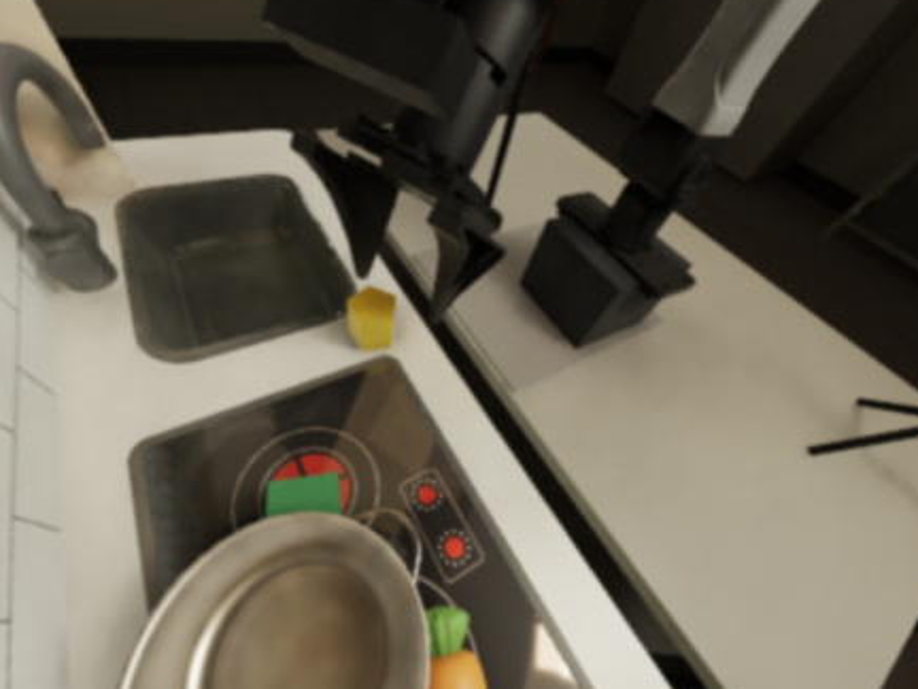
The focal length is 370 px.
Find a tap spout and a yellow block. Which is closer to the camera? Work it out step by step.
Tap spout: at (37, 203), depth ≈ 25.4 cm
Yellow block: at (368, 309), depth ≈ 29.2 cm
Depths: 25.4 < 29.2
Closer to the camera: tap spout
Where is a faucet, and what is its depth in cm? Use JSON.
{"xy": [92, 262], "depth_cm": 28.9}
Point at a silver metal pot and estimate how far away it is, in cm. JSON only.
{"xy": [309, 645], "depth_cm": 19.6}
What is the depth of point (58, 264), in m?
0.279
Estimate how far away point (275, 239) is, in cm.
46.7
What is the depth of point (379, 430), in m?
0.274
